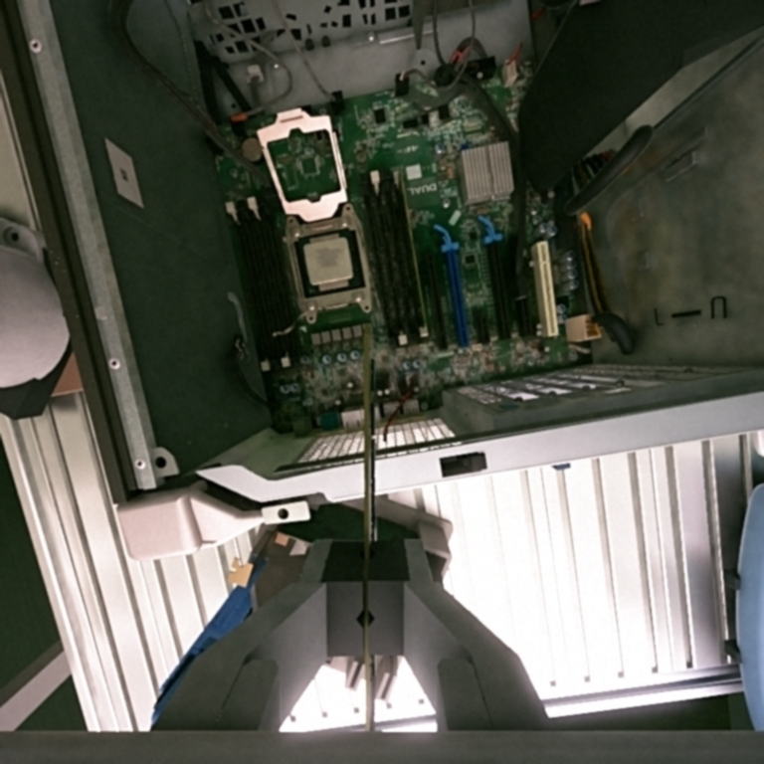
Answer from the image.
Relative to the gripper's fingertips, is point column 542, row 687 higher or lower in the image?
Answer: lower
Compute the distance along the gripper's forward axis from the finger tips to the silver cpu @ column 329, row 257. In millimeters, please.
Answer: 186
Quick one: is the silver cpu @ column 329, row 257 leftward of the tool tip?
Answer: yes
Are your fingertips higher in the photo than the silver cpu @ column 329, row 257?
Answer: no
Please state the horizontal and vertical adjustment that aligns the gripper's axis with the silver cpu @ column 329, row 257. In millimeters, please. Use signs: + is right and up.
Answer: -46, 159
